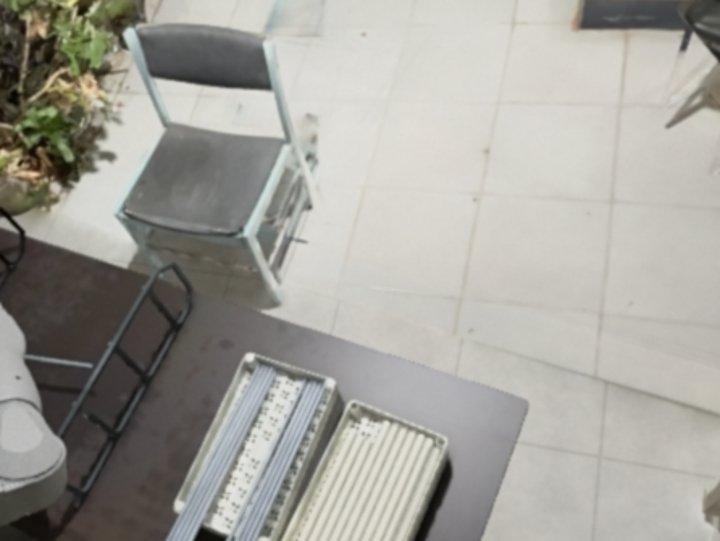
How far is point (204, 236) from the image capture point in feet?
6.99

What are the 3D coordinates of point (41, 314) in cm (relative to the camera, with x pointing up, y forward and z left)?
(-10.2, 160.0, 73.2)

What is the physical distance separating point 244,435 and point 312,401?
5.29 inches

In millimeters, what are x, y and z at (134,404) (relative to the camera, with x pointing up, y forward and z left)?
(-273, 1438, 462)

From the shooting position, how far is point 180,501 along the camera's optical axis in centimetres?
122.8

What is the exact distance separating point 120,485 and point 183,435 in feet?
0.50

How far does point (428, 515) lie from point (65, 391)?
2.573 feet

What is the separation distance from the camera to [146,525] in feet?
4.33

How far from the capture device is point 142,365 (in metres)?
1.49

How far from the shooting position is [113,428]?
1.43m

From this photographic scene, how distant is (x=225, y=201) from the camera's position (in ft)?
6.97

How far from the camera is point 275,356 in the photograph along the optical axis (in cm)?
146.3

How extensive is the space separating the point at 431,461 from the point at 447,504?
83 millimetres

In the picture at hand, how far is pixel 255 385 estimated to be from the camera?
1346mm

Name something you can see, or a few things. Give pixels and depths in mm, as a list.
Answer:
- grey chair [220, 180]: 2181 mm
- off-white plastic tray [304, 509]: 1258 mm
